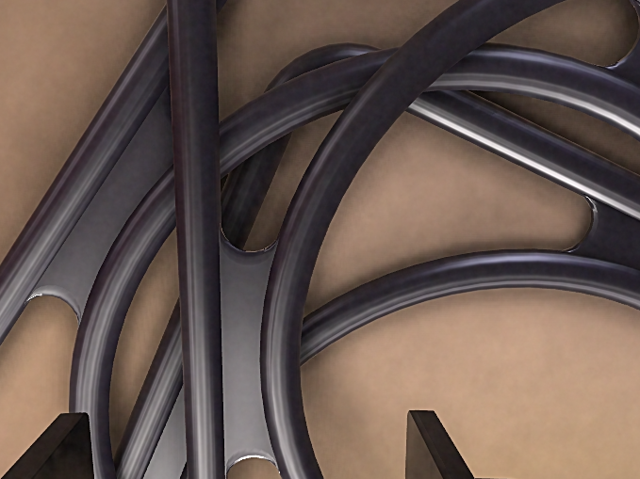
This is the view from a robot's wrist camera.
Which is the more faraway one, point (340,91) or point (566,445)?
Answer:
point (566,445)
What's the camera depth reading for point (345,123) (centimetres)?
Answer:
16.9
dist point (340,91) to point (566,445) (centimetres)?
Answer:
16.4
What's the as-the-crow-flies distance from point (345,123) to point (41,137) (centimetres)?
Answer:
10.3
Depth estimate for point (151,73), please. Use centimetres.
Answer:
16.9
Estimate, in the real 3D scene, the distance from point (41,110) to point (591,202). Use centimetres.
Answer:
19.1
